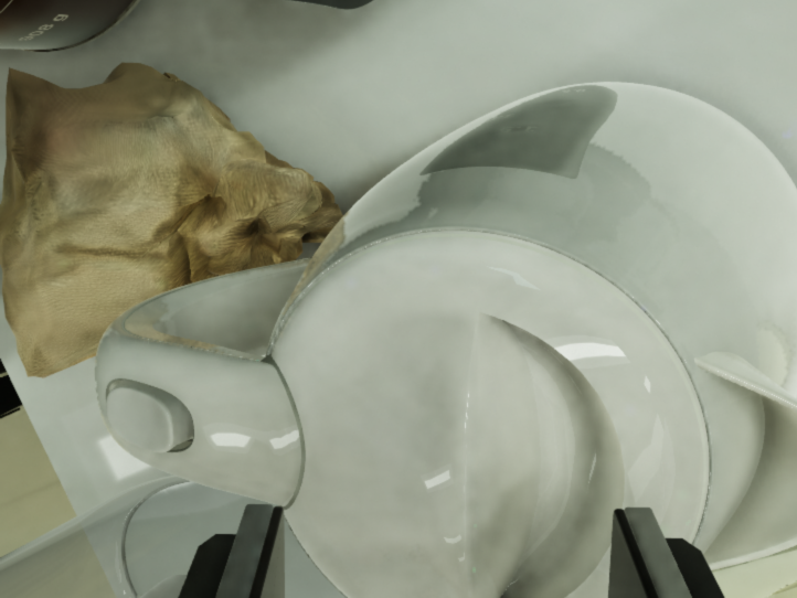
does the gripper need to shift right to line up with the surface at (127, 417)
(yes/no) no
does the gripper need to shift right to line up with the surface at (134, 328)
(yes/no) no
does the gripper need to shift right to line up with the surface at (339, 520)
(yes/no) no
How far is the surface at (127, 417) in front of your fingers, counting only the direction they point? The surface at (127, 417) is 6.9 centimetres ahead.
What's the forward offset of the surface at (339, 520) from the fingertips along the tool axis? The surface at (339, 520) is 3.9 centimetres ahead.
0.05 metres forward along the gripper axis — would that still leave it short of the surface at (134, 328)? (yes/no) yes
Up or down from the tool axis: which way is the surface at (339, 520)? The gripper should go down.
